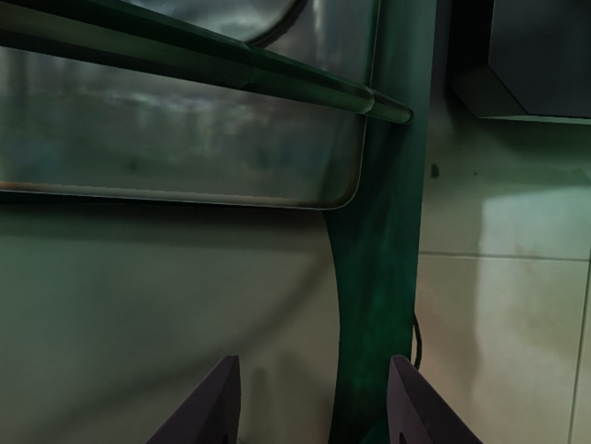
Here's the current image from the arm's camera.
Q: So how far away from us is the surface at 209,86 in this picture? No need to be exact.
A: 9 cm
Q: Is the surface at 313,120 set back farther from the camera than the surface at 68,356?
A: no
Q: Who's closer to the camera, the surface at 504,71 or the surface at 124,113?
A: the surface at 124,113
